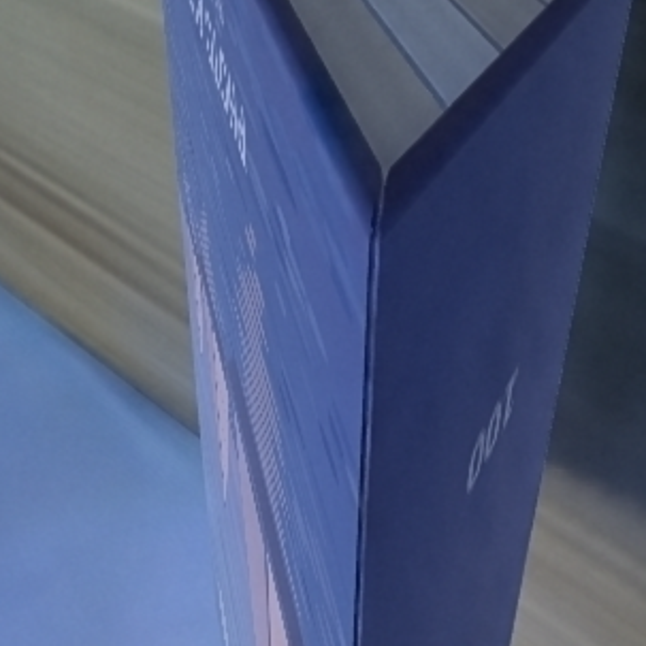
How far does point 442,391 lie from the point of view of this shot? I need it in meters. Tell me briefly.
Looking through the camera, point 442,391 is about 0.061 m away.
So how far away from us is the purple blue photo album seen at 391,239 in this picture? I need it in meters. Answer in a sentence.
Relative to the camera, the purple blue photo album seen at 391,239 sits at a depth of 0.045 m.
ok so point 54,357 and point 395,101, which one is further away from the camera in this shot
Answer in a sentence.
Ranking point 54,357 and point 395,101 by depth, the farther comes out as point 54,357.
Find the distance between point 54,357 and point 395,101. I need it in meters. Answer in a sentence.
The vector from point 54,357 to point 395,101 has a length of 0.447 m.
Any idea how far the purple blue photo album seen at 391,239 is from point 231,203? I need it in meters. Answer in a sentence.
A string stretched from the purple blue photo album seen at 391,239 to point 231,203 would measure 0.055 m.
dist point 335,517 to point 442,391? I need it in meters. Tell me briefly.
The distance of point 335,517 from point 442,391 is about 0.010 m.
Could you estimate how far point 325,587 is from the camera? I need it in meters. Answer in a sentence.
From the viewpoint of this photo, point 325,587 is 0.068 m away.
